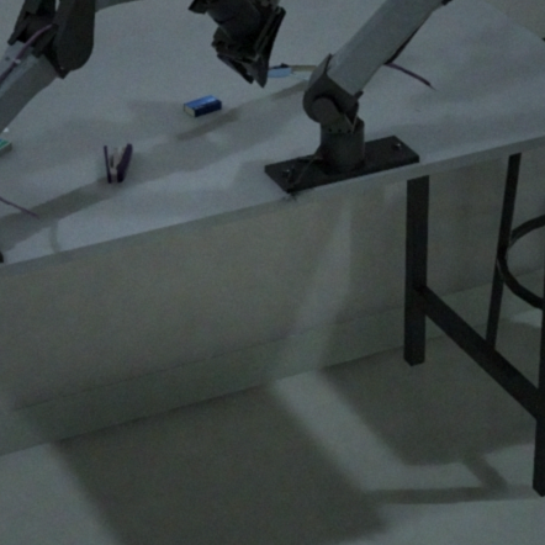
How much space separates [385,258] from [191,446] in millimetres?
506

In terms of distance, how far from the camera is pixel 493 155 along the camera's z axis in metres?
2.969

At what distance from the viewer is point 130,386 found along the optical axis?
3.649 m

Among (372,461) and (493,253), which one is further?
(493,253)

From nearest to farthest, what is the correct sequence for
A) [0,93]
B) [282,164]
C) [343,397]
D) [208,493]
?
[0,93] → [282,164] → [208,493] → [343,397]

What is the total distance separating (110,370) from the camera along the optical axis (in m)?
3.616

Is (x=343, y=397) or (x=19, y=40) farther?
(x=343, y=397)

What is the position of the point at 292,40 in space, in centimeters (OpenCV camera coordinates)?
(3.3, -37.3, 330.2)

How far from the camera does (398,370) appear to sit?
3.812 m

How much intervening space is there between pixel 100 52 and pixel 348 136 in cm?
58.6

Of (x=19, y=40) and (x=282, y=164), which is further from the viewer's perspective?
(x=282, y=164)

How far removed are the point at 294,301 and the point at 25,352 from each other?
1.681 feet

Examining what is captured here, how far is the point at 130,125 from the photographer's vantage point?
3045 millimetres

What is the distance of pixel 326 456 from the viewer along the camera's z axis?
3.579 metres

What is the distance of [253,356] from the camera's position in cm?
374.1

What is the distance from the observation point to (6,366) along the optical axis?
351.7 centimetres

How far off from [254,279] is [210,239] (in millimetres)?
131

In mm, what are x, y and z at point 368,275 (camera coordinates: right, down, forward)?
(175, 6, 3773)

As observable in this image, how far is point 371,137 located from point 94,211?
17.43 inches

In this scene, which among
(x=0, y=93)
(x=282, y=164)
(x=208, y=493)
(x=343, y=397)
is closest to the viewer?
(x=0, y=93)

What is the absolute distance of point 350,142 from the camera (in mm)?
2862

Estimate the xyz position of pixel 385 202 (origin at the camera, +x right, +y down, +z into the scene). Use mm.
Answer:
(203, -125, 3714)

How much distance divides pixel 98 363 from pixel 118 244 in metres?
0.869
